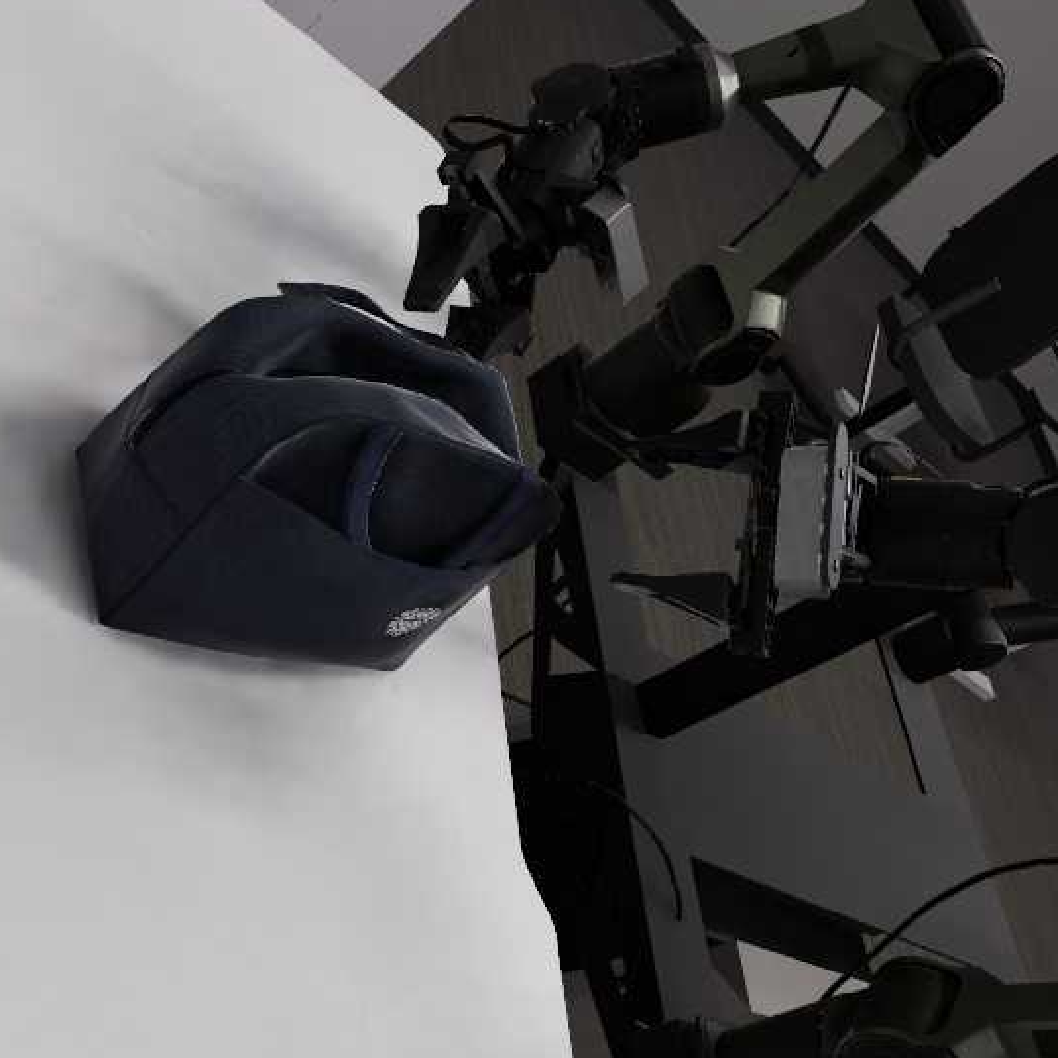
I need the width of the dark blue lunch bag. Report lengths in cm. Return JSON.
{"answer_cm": 24.0}
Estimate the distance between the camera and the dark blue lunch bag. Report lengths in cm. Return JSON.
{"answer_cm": 62.6}
